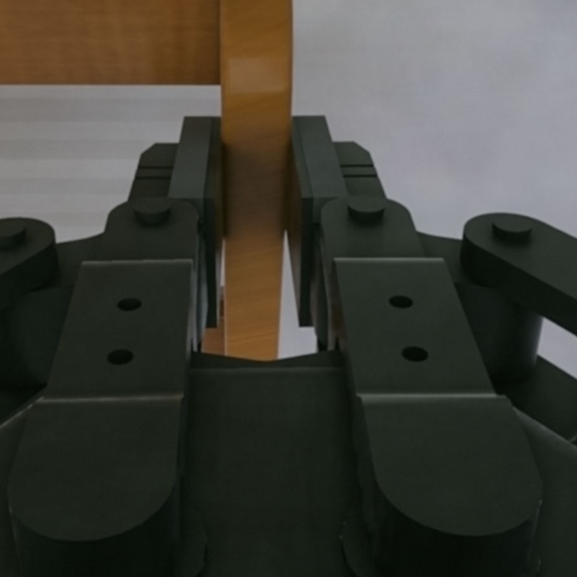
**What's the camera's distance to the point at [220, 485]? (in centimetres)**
It's 7.5cm away.

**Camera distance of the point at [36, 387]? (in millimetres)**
It's about 116mm away.

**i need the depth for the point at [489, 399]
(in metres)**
0.073m from the camera.

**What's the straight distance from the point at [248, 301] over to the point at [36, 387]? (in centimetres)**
About 6.3cm.

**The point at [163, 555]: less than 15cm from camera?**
yep

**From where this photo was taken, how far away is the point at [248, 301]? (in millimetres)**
Close to 172mm.

